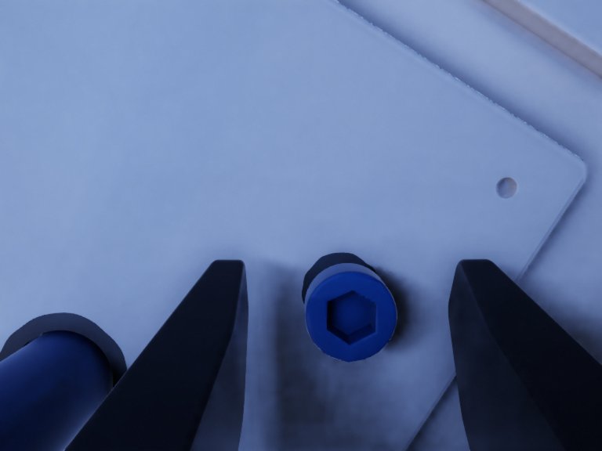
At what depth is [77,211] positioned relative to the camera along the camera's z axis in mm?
101

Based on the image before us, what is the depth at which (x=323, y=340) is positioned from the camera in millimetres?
84

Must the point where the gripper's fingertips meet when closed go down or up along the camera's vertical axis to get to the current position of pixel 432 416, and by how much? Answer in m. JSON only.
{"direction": "down", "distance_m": 0.027}

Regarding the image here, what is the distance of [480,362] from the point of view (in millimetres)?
71

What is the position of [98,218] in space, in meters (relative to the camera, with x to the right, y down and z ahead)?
(-0.033, -0.001, 0.101)

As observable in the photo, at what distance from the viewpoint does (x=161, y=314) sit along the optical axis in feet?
0.336

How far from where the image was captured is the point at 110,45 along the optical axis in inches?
3.87

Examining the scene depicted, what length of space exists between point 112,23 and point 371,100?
4.3 cm

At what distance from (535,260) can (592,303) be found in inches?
0.52

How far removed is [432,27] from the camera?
107 millimetres

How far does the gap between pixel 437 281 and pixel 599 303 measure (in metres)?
0.033

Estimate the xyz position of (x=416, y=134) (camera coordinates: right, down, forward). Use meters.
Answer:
(0.019, -0.015, 0.100)

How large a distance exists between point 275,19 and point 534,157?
4.7cm

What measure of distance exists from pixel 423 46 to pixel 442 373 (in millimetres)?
56

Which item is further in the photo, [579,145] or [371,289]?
[579,145]

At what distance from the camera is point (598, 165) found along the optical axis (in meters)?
0.109

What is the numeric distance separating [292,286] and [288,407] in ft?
0.068

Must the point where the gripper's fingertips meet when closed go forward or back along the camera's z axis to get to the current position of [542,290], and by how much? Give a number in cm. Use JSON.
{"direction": "forward", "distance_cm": 2.6}

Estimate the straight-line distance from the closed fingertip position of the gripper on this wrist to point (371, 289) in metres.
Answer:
0.004

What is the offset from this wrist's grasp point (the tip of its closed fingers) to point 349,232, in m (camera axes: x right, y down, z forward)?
(0.001, -0.007, 0.016)

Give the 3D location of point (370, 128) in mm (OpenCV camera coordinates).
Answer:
(11, -16, 100)

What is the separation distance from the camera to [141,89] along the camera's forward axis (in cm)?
9.9

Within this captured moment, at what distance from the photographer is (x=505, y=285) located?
2.93 inches
